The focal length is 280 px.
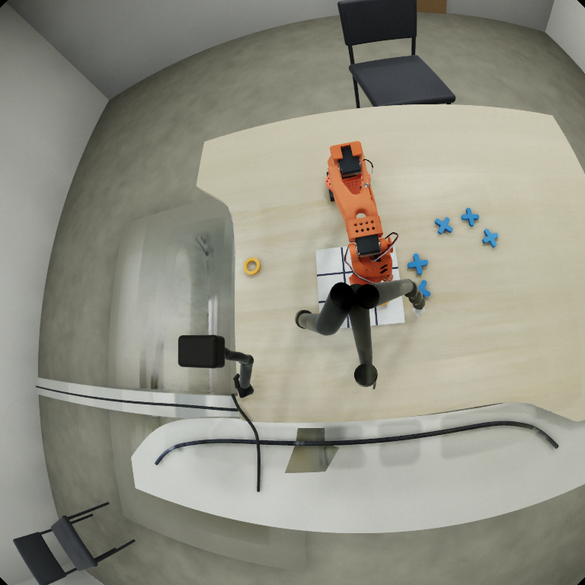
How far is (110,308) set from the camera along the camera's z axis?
1750mm

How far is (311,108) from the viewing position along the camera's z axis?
1677 millimetres

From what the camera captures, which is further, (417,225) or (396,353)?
(417,225)

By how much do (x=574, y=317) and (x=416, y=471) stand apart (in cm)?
53.3

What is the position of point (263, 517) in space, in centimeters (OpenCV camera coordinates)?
(-7.2, 57.1, 55.1)

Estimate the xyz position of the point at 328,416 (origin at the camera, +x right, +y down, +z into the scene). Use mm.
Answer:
(76, 261, 550)

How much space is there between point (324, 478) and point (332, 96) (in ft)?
7.073

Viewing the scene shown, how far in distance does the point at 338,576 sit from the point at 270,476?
125.4 cm

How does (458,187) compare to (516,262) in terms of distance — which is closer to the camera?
(516,262)

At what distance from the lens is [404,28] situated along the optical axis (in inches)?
34.47

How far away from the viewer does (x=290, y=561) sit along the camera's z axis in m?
1.070

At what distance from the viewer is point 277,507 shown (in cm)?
55.1

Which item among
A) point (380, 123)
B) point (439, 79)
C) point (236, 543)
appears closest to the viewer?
point (380, 123)

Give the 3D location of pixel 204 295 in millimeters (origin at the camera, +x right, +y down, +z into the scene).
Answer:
(-501, 15, 1548)

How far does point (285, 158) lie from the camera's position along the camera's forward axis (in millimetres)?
722

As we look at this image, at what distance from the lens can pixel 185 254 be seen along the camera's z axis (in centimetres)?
165.0

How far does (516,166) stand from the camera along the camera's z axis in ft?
1.784

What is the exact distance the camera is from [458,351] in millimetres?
509

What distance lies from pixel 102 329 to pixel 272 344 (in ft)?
5.781

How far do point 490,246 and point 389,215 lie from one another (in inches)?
10.08

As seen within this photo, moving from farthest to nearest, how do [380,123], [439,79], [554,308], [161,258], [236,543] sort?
[161,258] → [236,543] → [439,79] → [380,123] → [554,308]

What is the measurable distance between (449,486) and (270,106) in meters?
2.320
